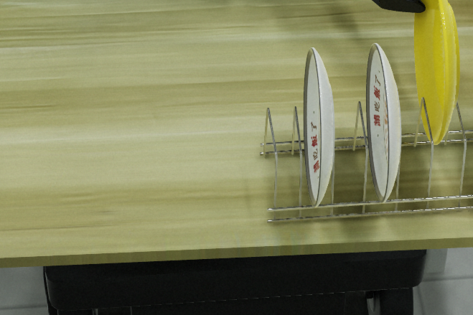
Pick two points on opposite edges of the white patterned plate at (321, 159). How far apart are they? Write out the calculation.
Physical span ≈ 16.3 cm
Opposite edges: (319, 54), (319, 204)
Span in pixels = 204 - 54 = 150 px
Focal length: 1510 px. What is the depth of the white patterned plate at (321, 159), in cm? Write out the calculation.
Depth = focal length * physical span / span in pixels = 1510 * 16.3 / 150 = 164.1 cm
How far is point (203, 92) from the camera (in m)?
1.871
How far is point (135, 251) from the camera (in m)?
1.698
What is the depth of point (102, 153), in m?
1.803
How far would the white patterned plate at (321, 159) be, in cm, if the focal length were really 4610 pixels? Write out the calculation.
Depth = focal length * physical span / span in pixels = 4610 * 16.3 / 150 = 501.0 cm
